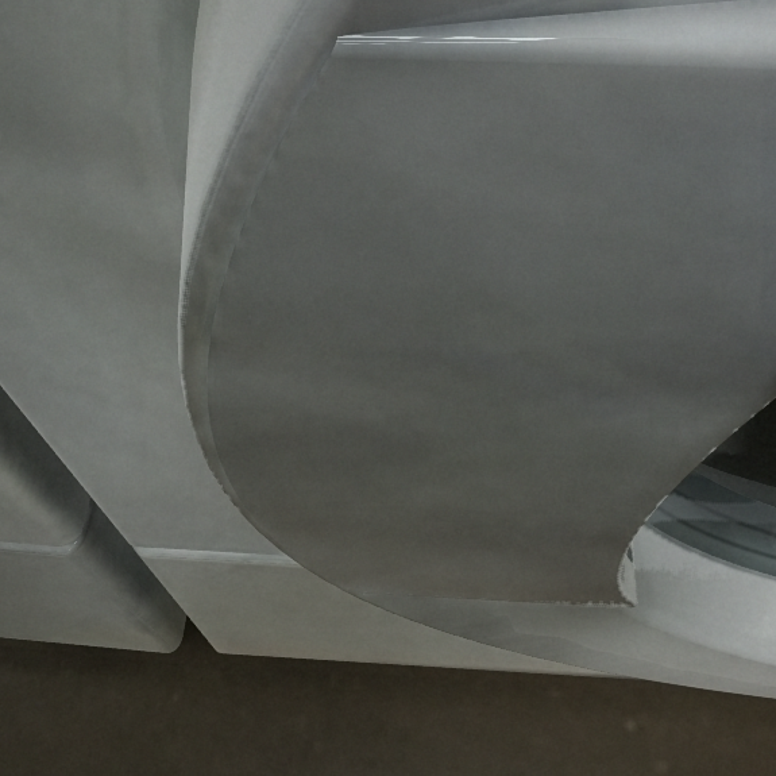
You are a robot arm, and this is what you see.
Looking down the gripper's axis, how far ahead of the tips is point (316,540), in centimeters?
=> Roughly 5.2 cm ahead of the tips.
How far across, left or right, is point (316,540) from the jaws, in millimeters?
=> Best guess: 12 mm left.
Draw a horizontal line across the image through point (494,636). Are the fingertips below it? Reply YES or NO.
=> NO.
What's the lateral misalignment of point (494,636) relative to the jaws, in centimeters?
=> Something like 3.3 cm right.
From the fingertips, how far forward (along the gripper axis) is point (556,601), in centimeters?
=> 7.7 cm along the approach axis.
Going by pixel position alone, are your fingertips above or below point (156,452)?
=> In the picture, the fingertips are above point (156,452).
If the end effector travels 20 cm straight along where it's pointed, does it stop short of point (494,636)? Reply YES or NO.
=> NO
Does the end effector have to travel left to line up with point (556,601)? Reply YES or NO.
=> NO
